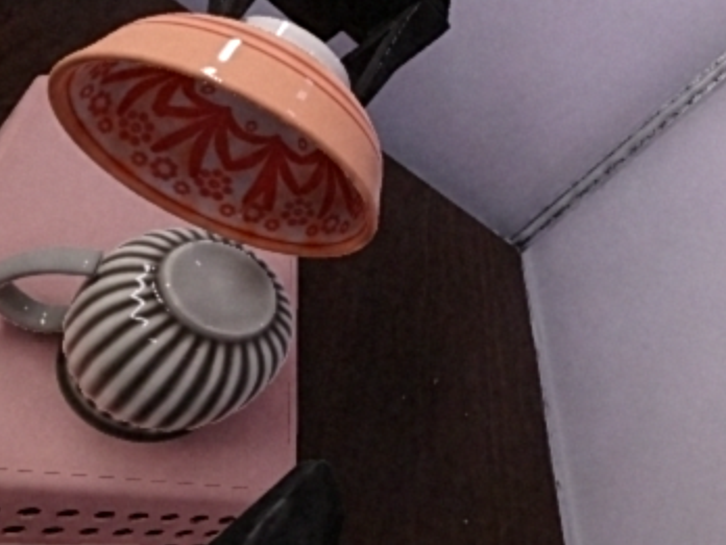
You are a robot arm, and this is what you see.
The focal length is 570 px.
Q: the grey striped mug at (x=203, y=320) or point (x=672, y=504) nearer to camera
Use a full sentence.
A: Out of the grey striped mug at (x=203, y=320) and point (x=672, y=504), closest to the camera is the grey striped mug at (x=203, y=320).
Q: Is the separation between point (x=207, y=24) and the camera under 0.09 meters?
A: no
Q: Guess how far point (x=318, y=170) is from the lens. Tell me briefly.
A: The z-distance from the camera to point (x=318, y=170) is 0.264 meters.
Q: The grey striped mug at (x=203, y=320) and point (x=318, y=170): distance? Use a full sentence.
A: The distance separating the grey striped mug at (x=203, y=320) and point (x=318, y=170) is roughly 0.087 meters.
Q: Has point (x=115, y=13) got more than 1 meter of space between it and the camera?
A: no
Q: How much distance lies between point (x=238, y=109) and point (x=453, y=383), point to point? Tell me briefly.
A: Point (x=238, y=109) and point (x=453, y=383) sit about 0.447 meters from each other.
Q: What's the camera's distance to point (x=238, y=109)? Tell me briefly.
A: The camera is separated from point (x=238, y=109) by 0.260 meters.
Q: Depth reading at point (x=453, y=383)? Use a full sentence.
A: Judging by eye, point (x=453, y=383) is 0.634 meters from the camera.
